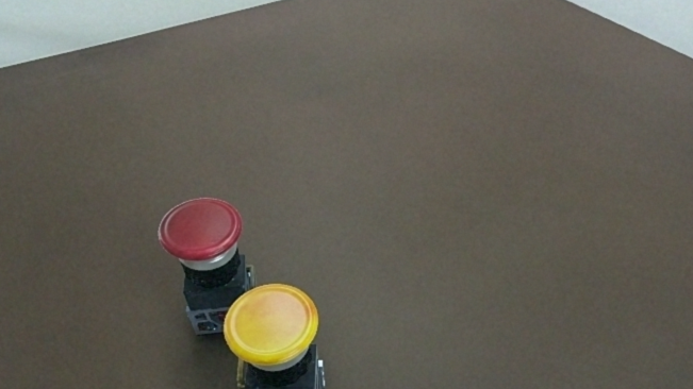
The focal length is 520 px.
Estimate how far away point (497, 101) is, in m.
0.465
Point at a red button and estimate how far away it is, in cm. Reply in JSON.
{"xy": [205, 241], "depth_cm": 24.5}
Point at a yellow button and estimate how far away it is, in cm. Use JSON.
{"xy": [286, 370], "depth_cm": 21.9}
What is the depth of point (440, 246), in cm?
34.7
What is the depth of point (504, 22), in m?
0.571
